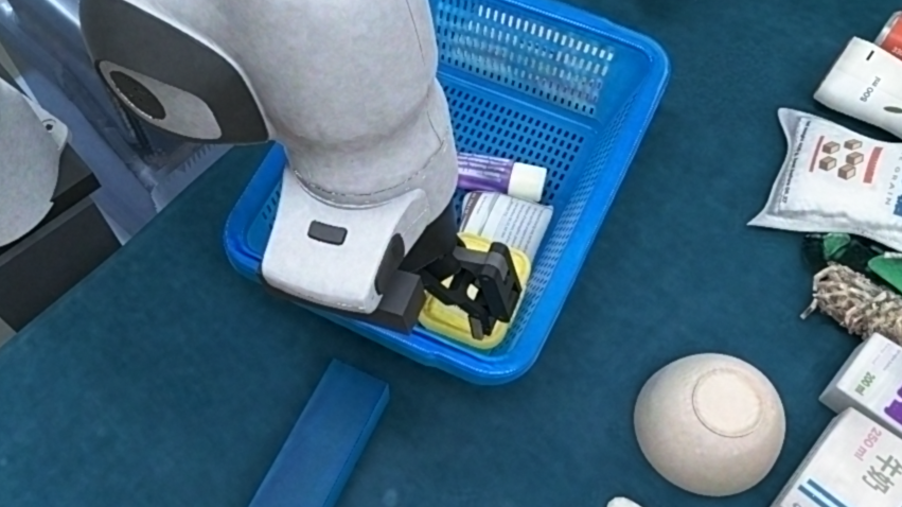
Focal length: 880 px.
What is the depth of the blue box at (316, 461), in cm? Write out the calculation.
Actual size ≈ 6.0 cm
Endpoints: (284, 444), (347, 478)
Apparent size = sqrt((347 - 284)^2 + (478 - 444)^2) = 72 px
Distance from the camera = focal length * actual size / apparent size = 880 * 6.0 / 72 = 73.3 cm
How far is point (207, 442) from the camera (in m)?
0.75
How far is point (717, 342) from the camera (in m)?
0.76
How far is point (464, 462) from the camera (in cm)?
72.8
